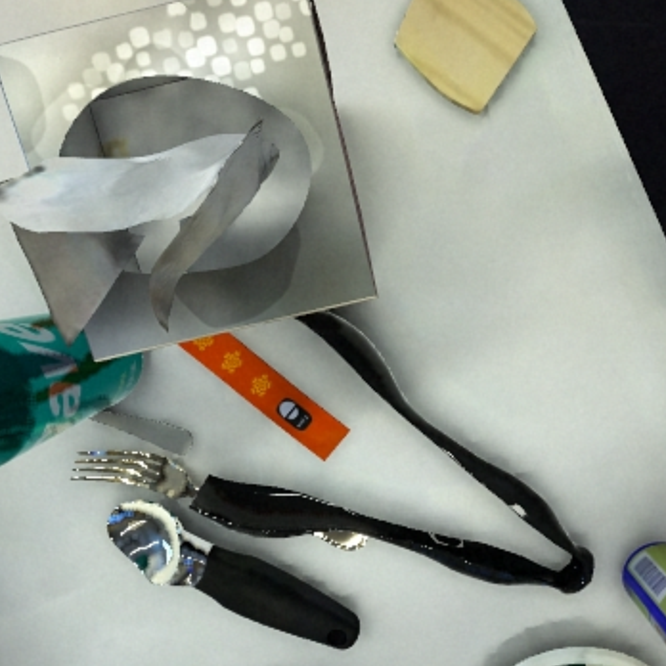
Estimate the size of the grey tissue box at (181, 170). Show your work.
Real size ≈ 10.1 cm
Edge pixels: (0, 212), (342, 133)
Size in pixels = √((342 − 0)² + (212 − 133)²) = 351 px
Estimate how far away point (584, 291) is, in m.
0.29
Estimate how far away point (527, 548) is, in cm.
31.9
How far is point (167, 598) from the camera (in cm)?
32.4
